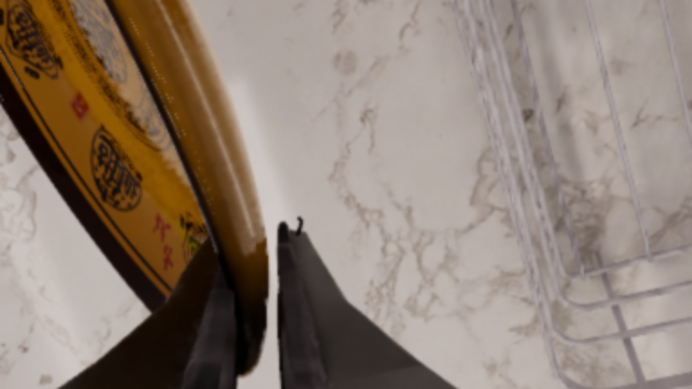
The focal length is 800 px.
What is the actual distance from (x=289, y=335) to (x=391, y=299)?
37.3cm

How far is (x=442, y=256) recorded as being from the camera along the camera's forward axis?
17.78 inches

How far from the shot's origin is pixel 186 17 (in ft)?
0.327

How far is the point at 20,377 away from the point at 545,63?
0.379 meters

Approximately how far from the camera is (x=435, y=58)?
1.391 ft

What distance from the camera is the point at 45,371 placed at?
1.668 feet

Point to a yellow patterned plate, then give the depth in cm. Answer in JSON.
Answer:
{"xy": [105, 58], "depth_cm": 16.5}

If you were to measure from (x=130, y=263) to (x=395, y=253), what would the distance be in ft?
0.862

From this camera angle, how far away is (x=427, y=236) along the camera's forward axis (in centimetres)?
45.0

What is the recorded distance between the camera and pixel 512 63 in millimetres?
420

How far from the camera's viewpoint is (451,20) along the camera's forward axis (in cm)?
41.8

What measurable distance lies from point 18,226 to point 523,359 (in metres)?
0.313

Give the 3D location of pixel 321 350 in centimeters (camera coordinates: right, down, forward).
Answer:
(-0.3, 1.8, 9.0)

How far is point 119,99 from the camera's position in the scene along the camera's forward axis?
0.173m

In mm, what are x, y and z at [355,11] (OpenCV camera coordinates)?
(4, -95, 423)
